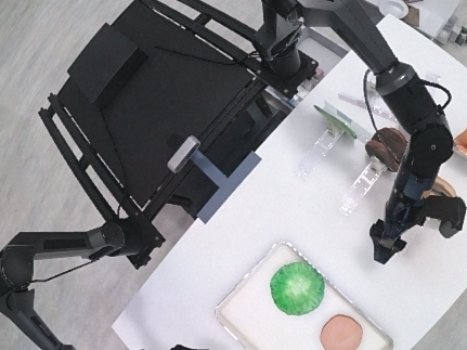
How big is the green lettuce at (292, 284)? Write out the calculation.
Actual span ~ 11.7 cm
Edges: (278, 270), (316, 308)
Apparent span = sqrt((316 - 278)**2 + (308 - 270)**2) = 54 px
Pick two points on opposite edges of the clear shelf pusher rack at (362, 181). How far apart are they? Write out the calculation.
Actual span ~ 14.0 cm
Edges: (340, 211), (380, 161)
Apparent span = sqrt((380 - 340)**2 + (211 - 161)**2) = 64 px
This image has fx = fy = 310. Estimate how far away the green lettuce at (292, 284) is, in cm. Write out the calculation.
Distance = focal length * actual span / apparent span = 310 * 11.7 / 54 = 67.2 cm
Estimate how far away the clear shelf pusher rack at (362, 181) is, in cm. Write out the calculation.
Distance = focal length * actual span / apparent span = 310 * 14.0 / 64 = 67.8 cm
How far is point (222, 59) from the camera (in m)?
0.802
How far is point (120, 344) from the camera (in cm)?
159.9
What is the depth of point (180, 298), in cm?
73.5
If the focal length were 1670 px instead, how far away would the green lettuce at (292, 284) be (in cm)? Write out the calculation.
Distance = focal length * actual span / apparent span = 1670 * 11.7 / 54 = 361.8 cm
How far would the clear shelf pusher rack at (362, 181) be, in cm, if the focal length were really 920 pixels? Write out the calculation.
Distance = focal length * actual span / apparent span = 920 * 14.0 / 64 = 201.2 cm
